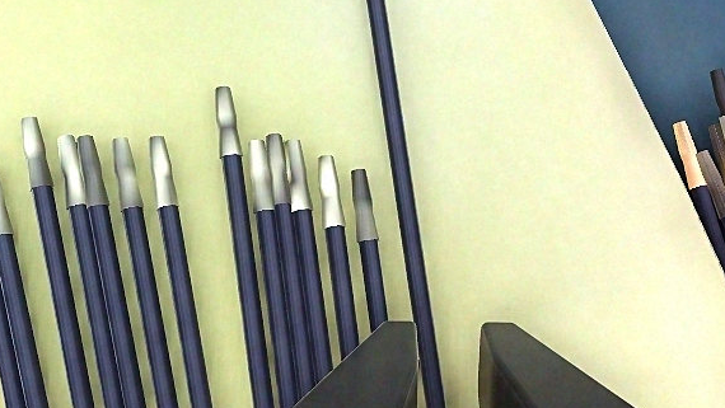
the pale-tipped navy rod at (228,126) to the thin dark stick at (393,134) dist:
2.4 cm
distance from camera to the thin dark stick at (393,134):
12.2 cm
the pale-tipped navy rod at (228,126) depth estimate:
12.2 cm
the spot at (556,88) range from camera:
12.7 cm
